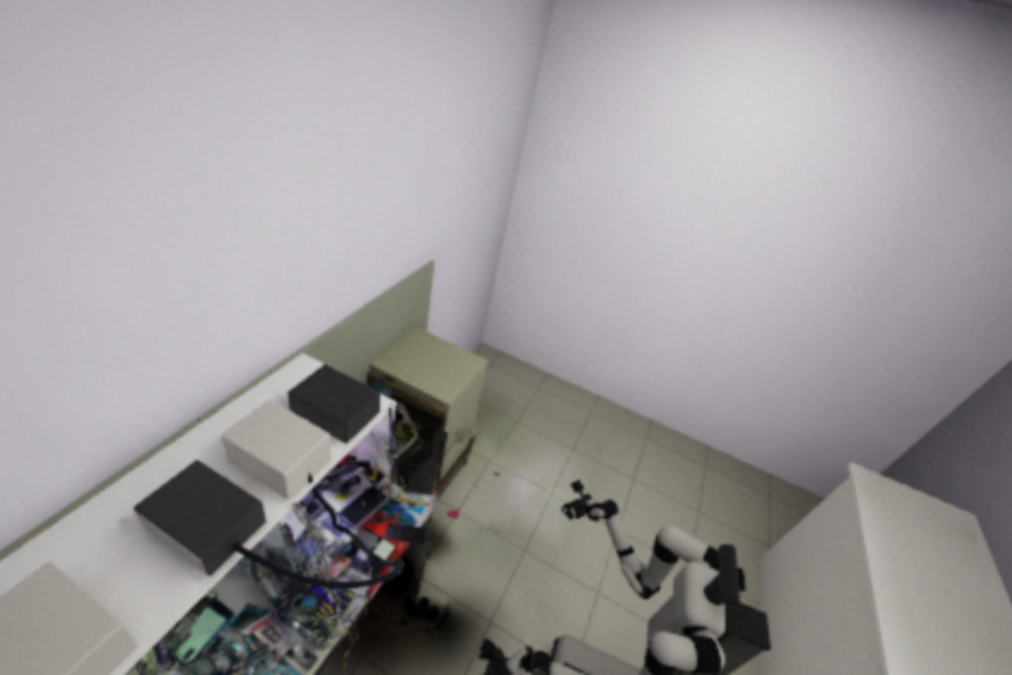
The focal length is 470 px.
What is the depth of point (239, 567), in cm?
166.5
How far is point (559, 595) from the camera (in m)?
2.61
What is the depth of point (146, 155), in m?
1.10
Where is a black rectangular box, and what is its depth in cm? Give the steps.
Pixel: (326, 409)
Endpoints: (302, 381), (368, 422)
Size in pixels = sqrt((368 - 302)^2 + (422 - 381)^2) = 78 px
Real size: about 27.3 cm
Distance = focal length * real size / size in pixels = 470 * 27.3 / 78 = 164.5 cm
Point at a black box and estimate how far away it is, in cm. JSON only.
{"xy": [222, 511], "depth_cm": 124.9}
